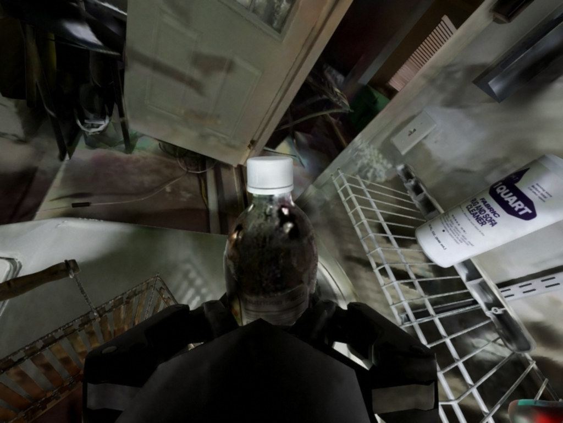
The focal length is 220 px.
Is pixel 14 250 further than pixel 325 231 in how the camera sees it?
No

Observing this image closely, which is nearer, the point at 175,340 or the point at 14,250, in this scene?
the point at 175,340

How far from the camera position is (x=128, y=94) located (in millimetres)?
1298

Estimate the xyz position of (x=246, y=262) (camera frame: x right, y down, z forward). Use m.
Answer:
(-0.021, 0.031, 0.132)

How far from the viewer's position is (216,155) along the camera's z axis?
1.719 metres

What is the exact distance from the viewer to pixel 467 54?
0.541 metres

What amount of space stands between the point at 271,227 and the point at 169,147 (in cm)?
199.7

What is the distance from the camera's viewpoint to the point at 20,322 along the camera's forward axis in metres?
0.306

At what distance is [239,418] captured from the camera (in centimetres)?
3.5

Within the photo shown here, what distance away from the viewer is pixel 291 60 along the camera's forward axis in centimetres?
125.3

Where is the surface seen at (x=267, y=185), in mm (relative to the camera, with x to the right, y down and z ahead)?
(-9, -16, 132)

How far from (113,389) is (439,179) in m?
0.685

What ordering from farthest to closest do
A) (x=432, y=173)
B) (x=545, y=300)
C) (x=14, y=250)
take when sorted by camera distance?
(x=432, y=173) > (x=545, y=300) > (x=14, y=250)

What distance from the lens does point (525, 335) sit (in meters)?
0.337

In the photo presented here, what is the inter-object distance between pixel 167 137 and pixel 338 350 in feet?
5.457

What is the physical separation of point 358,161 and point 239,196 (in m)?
1.082

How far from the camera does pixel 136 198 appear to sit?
4.693 ft
